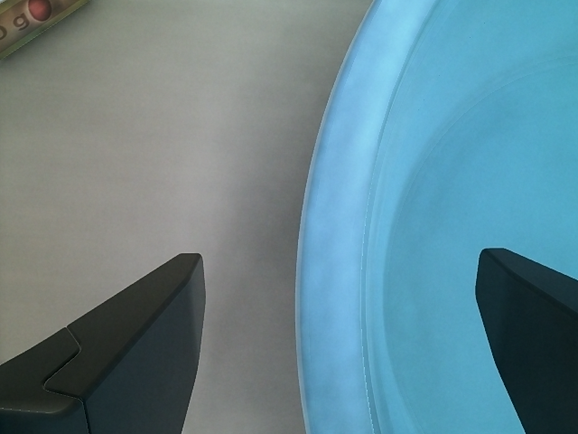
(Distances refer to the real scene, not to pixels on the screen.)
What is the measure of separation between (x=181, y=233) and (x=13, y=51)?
0.08 m

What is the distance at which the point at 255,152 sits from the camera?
20.7 centimetres

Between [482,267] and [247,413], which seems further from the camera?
[247,413]

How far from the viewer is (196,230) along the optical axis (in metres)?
0.20

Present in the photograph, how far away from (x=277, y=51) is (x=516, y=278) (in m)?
0.14

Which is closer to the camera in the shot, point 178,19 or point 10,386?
point 10,386

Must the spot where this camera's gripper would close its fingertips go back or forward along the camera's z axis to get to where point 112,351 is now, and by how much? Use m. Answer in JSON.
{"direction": "back", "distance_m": 0.042}

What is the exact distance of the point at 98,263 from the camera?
19.5 centimetres

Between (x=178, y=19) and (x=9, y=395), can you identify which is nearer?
(x=9, y=395)

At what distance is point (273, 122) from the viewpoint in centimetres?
20.9

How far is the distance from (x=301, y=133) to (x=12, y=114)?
96mm

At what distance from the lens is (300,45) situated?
0.21 metres

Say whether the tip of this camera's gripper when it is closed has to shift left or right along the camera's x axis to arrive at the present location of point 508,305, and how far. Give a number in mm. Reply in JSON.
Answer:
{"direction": "right", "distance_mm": 26}

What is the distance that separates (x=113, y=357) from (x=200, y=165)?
14.0 cm

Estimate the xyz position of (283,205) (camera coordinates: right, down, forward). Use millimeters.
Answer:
(-2, -4, 206)

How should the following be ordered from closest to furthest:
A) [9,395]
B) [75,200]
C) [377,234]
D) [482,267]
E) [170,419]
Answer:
[9,395], [170,419], [482,267], [377,234], [75,200]

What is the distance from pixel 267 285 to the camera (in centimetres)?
20.2

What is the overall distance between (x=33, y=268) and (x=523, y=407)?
0.15 metres

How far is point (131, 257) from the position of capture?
197 millimetres

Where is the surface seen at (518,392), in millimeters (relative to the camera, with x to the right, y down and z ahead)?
(36, 28, 95)

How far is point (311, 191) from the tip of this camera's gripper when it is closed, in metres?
0.02

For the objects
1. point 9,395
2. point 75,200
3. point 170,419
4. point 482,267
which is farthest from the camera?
point 75,200

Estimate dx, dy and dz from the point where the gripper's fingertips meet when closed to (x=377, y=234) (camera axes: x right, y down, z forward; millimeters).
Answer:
(13, -7, 39)

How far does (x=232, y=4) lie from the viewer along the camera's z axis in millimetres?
212

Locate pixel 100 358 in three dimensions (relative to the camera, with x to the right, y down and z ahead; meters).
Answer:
(-0.021, 0.016, 0.068)

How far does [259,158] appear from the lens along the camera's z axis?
0.21m

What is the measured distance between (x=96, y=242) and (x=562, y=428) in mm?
153
